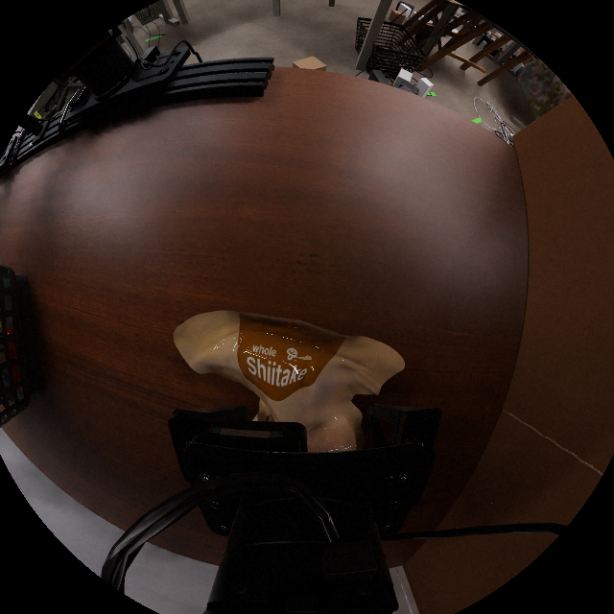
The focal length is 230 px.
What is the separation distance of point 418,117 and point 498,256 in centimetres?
18.5

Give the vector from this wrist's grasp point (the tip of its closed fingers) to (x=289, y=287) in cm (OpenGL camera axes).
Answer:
(-1.5, 10.1, -1.9)

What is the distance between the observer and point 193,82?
15.2cm

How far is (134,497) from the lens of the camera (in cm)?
20.8

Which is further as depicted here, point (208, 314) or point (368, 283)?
point (368, 283)

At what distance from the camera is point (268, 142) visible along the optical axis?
7.21 inches

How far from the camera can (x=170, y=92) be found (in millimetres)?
152

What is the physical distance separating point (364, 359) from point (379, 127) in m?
0.228

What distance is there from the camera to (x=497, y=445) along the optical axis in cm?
20.3

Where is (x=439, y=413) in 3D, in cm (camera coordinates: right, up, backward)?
(6.9, -5.6, -10.0)

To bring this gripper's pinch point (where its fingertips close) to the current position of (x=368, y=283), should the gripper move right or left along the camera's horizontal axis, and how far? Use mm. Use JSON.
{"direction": "right", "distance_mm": 53}

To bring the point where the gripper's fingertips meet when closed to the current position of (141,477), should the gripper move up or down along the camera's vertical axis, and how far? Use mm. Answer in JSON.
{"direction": "down", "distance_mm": 149}

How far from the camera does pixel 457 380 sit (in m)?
0.210

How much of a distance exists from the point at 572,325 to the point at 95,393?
554mm

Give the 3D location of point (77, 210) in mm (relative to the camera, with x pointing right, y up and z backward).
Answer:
(-288, 121, -175)

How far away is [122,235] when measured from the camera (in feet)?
0.599

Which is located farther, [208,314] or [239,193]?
[239,193]

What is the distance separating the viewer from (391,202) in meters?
0.193

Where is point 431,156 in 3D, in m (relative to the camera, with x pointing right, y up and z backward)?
(0.133, 0.161, -0.191)

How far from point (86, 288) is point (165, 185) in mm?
149

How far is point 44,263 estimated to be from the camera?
0.576 feet

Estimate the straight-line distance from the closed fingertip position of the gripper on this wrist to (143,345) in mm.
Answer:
170

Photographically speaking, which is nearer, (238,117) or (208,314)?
(208,314)

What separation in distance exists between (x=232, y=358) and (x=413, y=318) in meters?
0.159

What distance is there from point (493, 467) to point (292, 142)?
0.460 m
